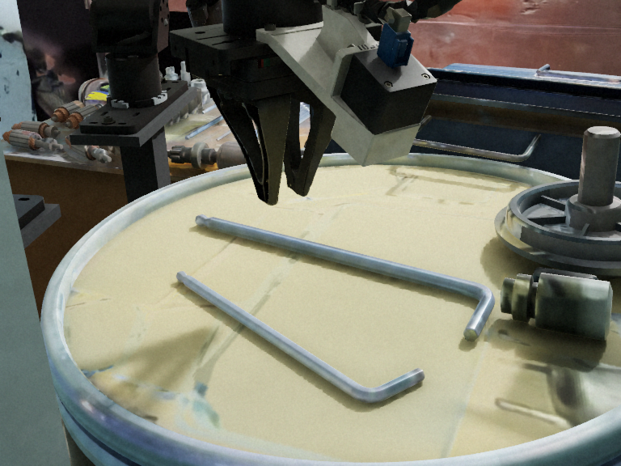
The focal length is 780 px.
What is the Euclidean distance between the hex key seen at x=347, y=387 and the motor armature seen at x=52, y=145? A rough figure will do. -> 100 centimeters
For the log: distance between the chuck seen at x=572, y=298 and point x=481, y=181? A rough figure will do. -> 23 centimeters
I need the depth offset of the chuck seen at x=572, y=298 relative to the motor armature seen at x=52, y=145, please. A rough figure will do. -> -84 centimeters
